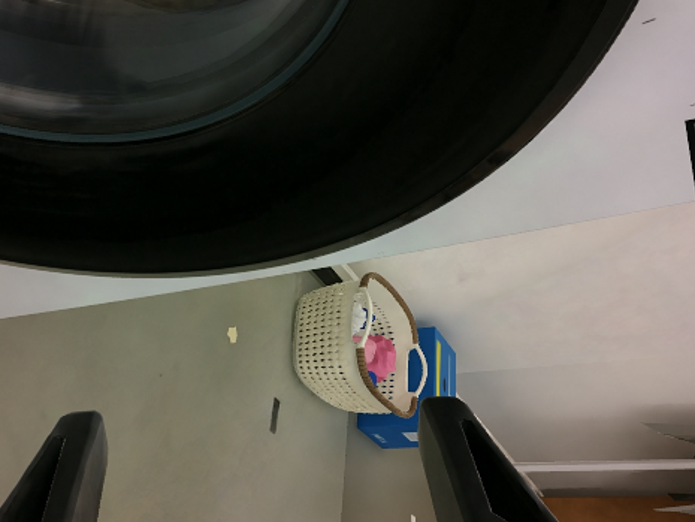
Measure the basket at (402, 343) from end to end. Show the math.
True span ≈ 26.3 cm
Edge pixels: (338, 284), (373, 412)
Span in the image = √((373 − 338)² + (412 − 284)²) = 133 px
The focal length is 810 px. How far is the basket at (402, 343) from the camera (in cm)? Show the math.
Depth = focal length × true span ÷ span in the image = 810 × 26.3 ÷ 133 = 160.2 cm
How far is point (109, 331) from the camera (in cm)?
106.6
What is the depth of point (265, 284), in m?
1.462
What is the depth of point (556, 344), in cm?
183.7
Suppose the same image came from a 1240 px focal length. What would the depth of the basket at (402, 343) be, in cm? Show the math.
Depth = focal length × true span ÷ span in the image = 1240 × 26.3 ÷ 133 = 245.2 cm
